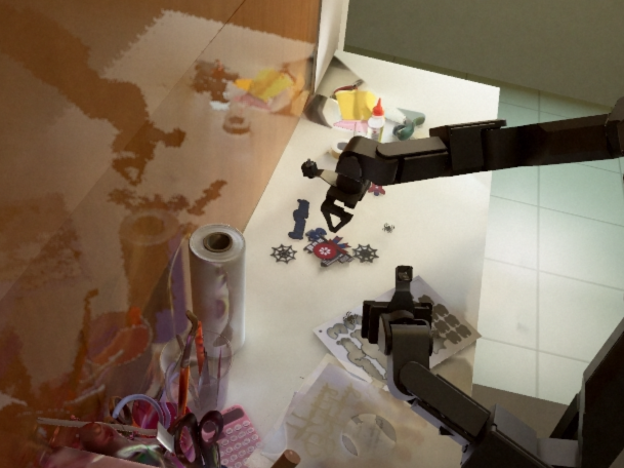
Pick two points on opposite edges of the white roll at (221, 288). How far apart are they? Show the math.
Real size: about 9.1 cm
Opposite edges: (191, 288), (244, 288)
Size in pixels = 244 - 191 = 53 px
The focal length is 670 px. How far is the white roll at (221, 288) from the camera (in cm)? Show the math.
Depth = focal length * real size / size in pixels = 670 * 9.1 / 53 = 115.0 cm
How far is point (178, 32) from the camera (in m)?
0.92
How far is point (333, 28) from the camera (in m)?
2.07
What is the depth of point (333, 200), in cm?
136.9
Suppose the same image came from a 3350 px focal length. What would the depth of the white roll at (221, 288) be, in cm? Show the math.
Depth = focal length * real size / size in pixels = 3350 * 9.1 / 53 = 575.2 cm
